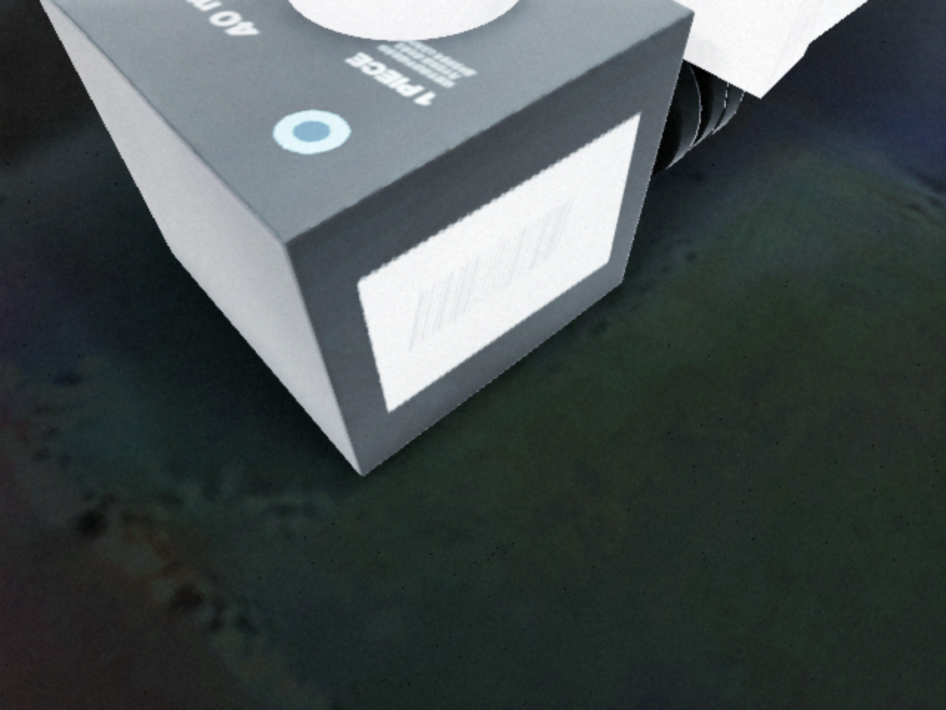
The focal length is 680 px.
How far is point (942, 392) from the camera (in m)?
0.191
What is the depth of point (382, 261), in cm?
12.3
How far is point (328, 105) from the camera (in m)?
0.123
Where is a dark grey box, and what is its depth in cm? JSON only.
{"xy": [401, 284], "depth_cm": 13.2}
